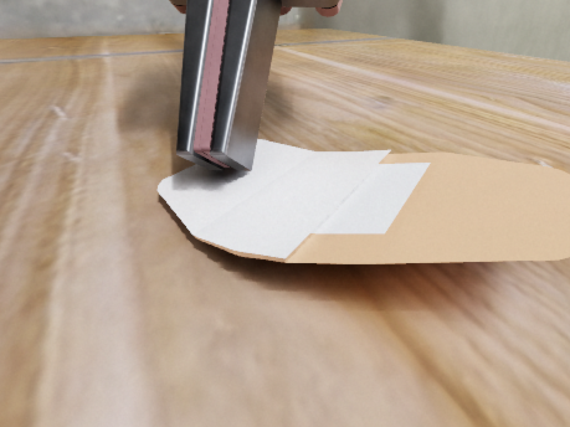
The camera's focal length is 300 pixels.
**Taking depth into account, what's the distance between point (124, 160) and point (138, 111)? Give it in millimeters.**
61 millimeters

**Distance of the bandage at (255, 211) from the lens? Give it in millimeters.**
76 millimeters

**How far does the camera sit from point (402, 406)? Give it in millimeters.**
43 millimeters

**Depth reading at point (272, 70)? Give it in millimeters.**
244 millimeters

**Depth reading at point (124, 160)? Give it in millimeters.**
120 millimeters

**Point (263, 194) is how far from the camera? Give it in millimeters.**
84 millimeters

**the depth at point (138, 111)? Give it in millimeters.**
168 millimeters

